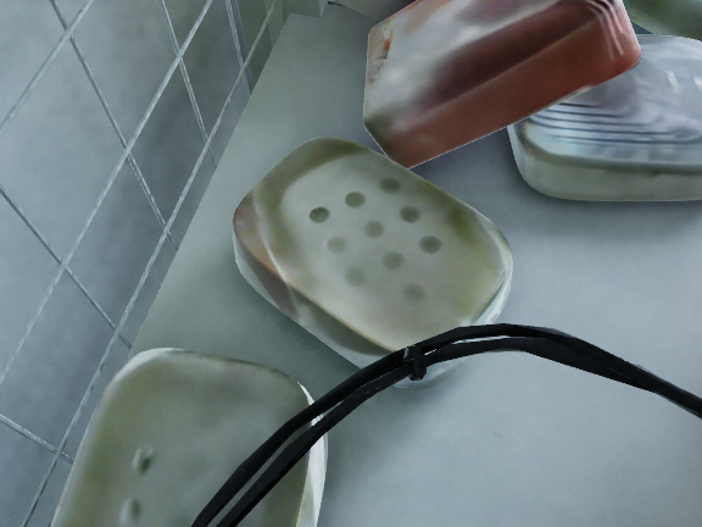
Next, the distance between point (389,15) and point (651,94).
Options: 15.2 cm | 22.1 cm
15.2 cm
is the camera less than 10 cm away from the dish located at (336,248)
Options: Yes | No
No
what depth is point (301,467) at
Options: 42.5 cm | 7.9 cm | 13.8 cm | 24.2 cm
24.2 cm
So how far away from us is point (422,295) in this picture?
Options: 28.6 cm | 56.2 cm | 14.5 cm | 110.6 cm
28.6 cm
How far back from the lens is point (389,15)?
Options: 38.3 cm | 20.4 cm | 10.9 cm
38.3 cm
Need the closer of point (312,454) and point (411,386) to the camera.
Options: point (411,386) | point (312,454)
point (312,454)
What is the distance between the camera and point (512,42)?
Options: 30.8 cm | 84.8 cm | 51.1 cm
30.8 cm
